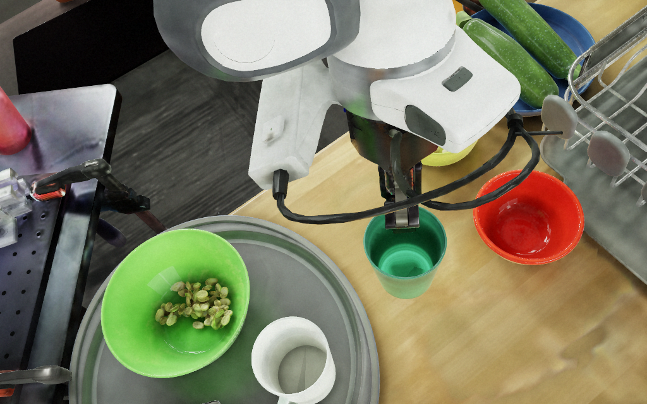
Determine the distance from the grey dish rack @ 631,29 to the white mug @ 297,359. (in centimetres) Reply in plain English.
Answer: The distance separating the grey dish rack @ 631,29 and the white mug @ 297,359 is roughly 51.4 cm.
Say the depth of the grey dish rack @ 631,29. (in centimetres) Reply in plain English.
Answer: From the look of it, the grey dish rack @ 631,29 is 61.4 cm from the camera.
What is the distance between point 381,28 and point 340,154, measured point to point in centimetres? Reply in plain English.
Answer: Measured point to point, point 381,28 and point 340,154 are 38.8 cm apart.
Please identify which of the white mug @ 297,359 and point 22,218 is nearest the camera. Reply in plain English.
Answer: Between point 22,218 and the white mug @ 297,359, the nearer to the camera turns out to be the white mug @ 297,359.
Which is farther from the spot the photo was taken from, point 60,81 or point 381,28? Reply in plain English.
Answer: For point 60,81 versus point 381,28, the deeper object is point 60,81.
